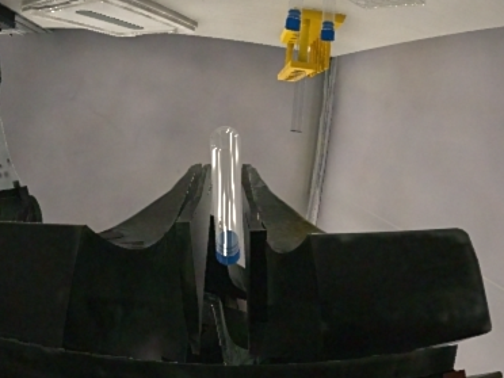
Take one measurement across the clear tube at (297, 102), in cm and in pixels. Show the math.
True size ≈ 9.5 cm
Opposite edges: (296, 131), (300, 70)
Apparent size = √((300 − 296)² + (131 − 70)²) = 61 px
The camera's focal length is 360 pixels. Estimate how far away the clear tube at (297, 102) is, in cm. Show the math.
Distance from the camera = focal length × true size / apparent size = 360 × 9.5 / 61 = 56.1 cm
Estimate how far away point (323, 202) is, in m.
0.991
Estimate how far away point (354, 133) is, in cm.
83.7
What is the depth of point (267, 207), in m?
0.096
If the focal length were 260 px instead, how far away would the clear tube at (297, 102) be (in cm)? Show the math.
Distance from the camera = focal length × true size / apparent size = 260 × 9.5 / 61 = 40.5 cm
